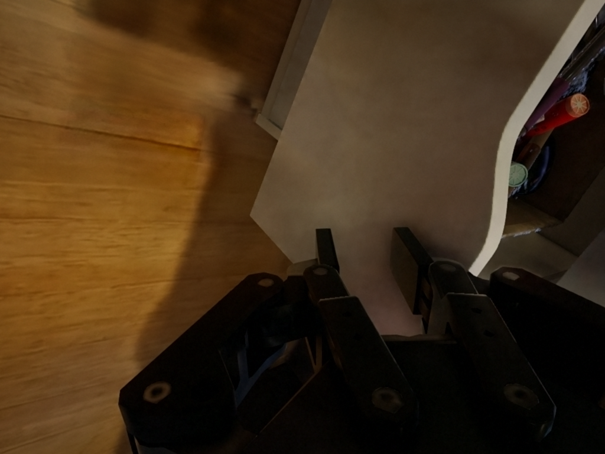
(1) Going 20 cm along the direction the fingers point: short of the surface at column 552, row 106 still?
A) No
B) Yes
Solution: A
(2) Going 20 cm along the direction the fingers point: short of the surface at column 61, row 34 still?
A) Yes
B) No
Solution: A
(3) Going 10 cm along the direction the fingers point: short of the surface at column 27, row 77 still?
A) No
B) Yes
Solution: B
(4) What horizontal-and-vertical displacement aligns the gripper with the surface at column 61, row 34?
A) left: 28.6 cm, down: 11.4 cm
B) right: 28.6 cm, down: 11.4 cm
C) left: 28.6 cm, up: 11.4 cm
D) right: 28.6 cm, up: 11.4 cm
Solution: C
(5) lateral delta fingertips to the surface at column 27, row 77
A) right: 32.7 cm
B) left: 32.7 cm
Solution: B
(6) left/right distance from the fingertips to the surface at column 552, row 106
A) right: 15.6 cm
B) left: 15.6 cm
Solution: A
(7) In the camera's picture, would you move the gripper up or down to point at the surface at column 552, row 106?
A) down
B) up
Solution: B
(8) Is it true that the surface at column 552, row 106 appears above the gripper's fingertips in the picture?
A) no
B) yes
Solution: B
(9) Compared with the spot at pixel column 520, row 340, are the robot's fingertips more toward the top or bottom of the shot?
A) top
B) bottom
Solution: A
